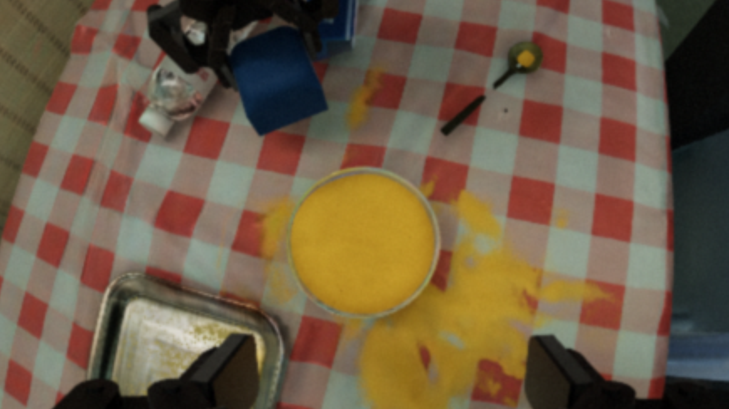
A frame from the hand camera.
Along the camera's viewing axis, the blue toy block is 0.333 m out.
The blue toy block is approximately 0.058 m in width.
